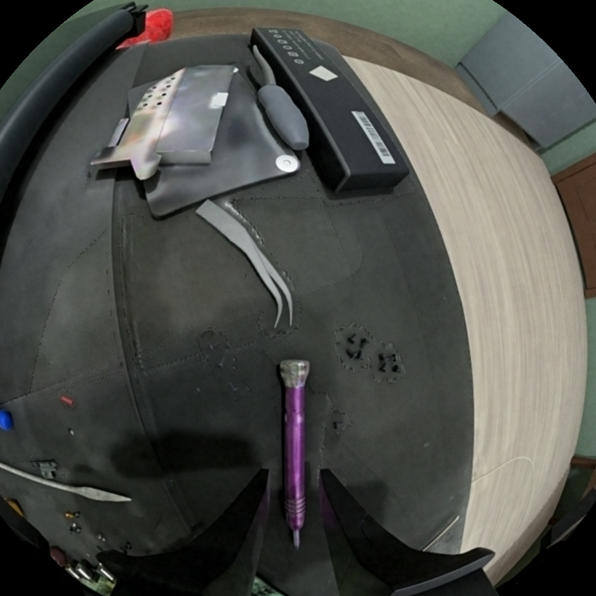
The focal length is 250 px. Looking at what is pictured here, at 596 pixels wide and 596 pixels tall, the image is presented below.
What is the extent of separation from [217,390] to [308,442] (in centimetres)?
5.3

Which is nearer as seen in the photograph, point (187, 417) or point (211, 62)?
point (187, 417)

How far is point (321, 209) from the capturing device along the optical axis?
5.27 inches

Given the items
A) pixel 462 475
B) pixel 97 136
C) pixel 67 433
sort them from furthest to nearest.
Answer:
pixel 462 475 → pixel 97 136 → pixel 67 433

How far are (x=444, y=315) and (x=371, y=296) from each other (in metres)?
0.059

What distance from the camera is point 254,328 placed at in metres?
0.114

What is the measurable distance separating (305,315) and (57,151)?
0.676 ft

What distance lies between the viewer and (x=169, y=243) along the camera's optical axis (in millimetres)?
110

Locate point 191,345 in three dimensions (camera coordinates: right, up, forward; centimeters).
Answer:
(-4.9, -2.2, 10.5)

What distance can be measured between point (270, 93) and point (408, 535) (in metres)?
0.328

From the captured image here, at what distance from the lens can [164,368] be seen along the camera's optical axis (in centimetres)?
10.0

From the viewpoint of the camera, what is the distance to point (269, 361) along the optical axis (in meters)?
0.113

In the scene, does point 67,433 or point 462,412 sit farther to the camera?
point 462,412

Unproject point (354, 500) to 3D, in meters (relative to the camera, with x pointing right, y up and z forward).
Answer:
(0.020, -0.071, 0.066)

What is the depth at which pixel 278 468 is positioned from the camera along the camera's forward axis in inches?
4.13

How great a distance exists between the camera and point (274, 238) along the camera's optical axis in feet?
0.407

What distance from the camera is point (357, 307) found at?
0.129 meters
